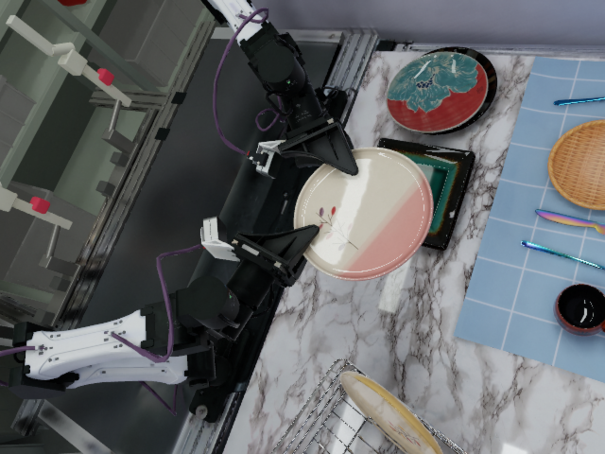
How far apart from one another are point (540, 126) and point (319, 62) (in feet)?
1.90

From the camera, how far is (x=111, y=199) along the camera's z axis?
4.634 feet

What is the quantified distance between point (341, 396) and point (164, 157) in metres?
0.84

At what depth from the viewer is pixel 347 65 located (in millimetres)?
1221

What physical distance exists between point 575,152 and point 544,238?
17.9 centimetres

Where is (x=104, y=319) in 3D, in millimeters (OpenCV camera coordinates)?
(-504, 235, 1255)

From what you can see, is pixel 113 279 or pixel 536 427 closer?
pixel 536 427

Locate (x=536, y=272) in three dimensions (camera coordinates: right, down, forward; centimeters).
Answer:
(42.3, 8.3, 85.5)

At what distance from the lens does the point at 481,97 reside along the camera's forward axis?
990 millimetres

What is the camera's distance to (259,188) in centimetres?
119.3

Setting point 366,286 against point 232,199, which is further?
point 232,199

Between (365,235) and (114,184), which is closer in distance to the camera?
(365,235)

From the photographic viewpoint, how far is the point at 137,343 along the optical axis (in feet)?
2.23

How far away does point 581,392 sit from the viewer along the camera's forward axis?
76.3cm

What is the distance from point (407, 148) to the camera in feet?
3.36

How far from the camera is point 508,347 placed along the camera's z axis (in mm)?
832

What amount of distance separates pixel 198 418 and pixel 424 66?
91.0 centimetres
